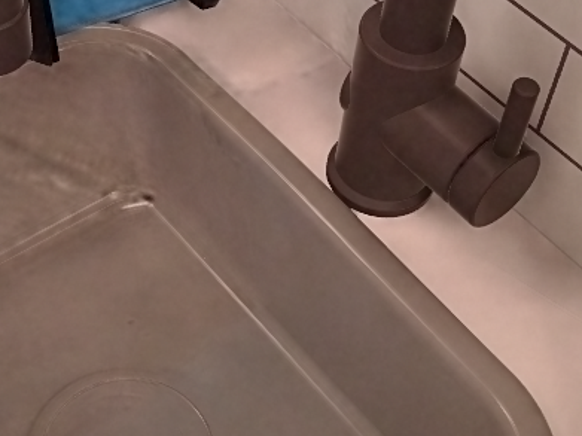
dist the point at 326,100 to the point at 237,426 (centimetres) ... 11.8
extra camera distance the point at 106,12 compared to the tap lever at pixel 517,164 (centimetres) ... 8.7
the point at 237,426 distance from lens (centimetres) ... 41.3
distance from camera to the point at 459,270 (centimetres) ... 38.3
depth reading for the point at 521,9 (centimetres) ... 35.3
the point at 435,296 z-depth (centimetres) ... 37.0
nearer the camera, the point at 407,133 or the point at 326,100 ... point at 407,133
